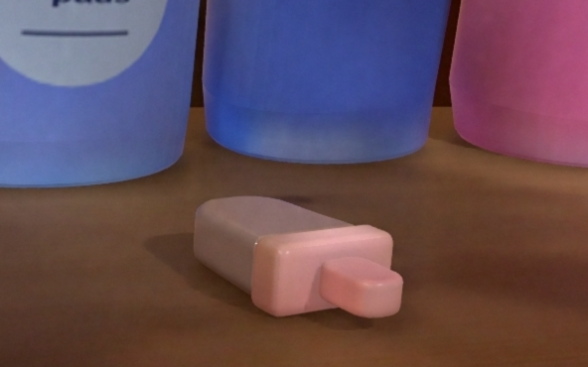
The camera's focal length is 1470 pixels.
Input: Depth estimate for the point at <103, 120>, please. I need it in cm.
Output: I'd say 42 centimetres.
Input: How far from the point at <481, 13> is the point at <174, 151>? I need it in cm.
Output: roughly 12 centimetres
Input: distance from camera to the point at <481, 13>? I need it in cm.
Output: It's roughly 51 centimetres from the lens.
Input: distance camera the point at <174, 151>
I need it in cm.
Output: 45 centimetres or so.
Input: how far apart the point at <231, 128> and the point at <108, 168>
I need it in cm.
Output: Roughly 6 centimetres in a straight line.
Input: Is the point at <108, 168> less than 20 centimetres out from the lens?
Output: no
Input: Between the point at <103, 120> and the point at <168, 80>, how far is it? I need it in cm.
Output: That's roughly 3 centimetres.
